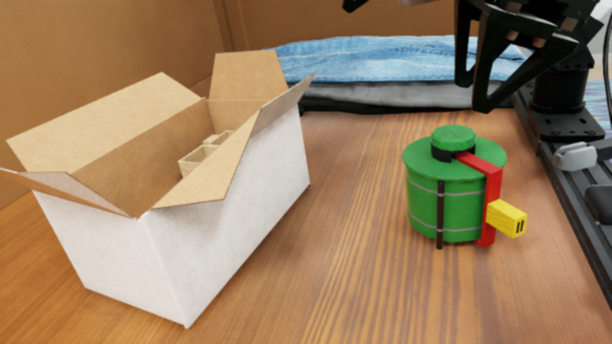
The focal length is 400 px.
Q1. Tell me if the black clothing near (311, 107) is farther away than the hat near (433, 156). Answer yes or no.
A1. yes

Q2. quick check: the yellow block near (510, 224) or the carton near (126, 207) closer to cam?
A2. the yellow block

Q3. Any idea how far the point at (195, 201) is from the yellow block near (510, 224)?
A3. 25.7 cm

Q4. How far apart, point to point, are the point at (296, 85) and the point at (560, 40)?
A4. 21.5 cm

Q5. How far does the point at (560, 40) lie from the point of view of this shot?
A5. 28.0 cm

